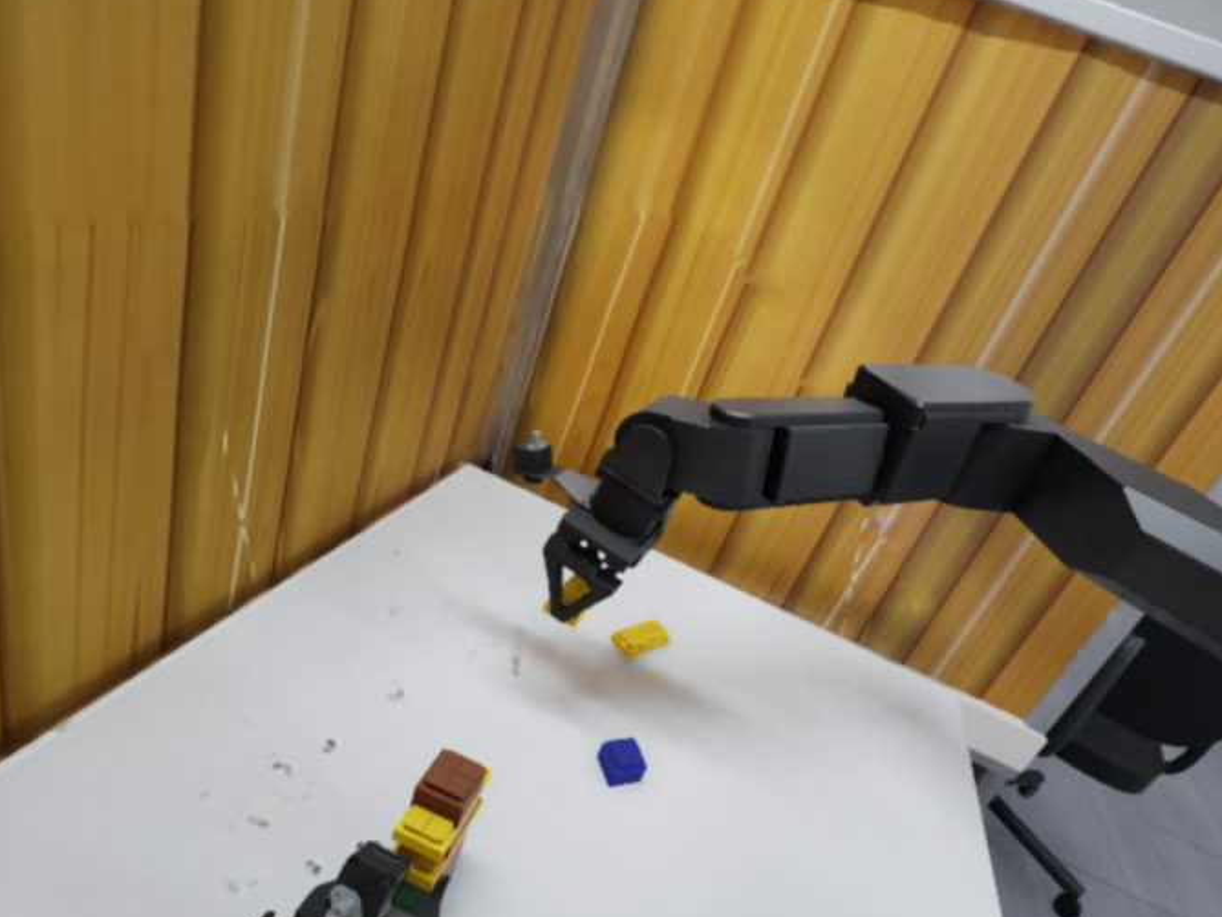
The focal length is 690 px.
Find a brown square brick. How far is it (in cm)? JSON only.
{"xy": [447, 793], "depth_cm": 40.7}
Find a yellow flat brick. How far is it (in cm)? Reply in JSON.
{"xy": [439, 831], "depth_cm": 40.4}
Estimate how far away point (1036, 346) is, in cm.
81.2
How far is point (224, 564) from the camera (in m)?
0.59
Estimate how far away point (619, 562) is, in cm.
53.4
